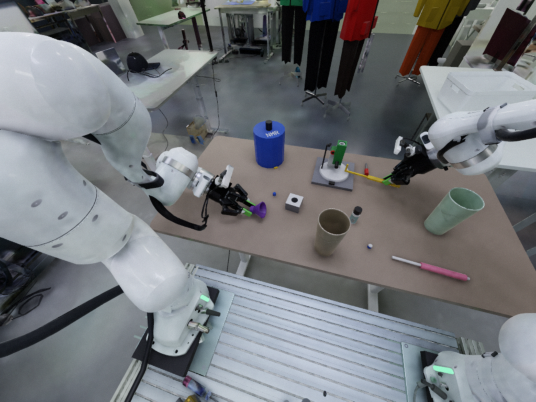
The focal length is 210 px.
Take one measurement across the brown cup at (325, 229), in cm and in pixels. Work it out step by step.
Real size: about 8.4 cm
Opposite edges: (317, 223), (341, 240)
Apparent size = sqrt((341 - 317)^2 + (240 - 223)^2) = 29 px
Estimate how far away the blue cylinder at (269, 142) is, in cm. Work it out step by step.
Real size: about 20.7 cm
Opposite edges: (269, 119), (269, 168)
Apparent size = 168 - 119 = 49 px
Distance = focal length * real size / apparent size = 210 * 20.7 / 49 = 88.7 cm
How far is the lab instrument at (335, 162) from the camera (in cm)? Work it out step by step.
Real size: about 19.1 cm
Opposite edges: (331, 187), (340, 140)
Apparent size = sqrt((340 - 331)^2 + (187 - 140)^2) = 48 px
Distance = focal length * real size / apparent size = 210 * 19.1 / 48 = 83.6 cm
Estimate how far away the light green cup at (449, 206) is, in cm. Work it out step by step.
Real size: about 9.2 cm
Opposite edges: (443, 197), (460, 222)
Apparent size = sqrt((460 - 443)^2 + (222 - 197)^2) = 30 px
Distance = focal length * real size / apparent size = 210 * 9.2 / 30 = 64.4 cm
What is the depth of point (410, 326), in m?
0.698
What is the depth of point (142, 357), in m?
0.609
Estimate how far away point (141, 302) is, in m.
0.366
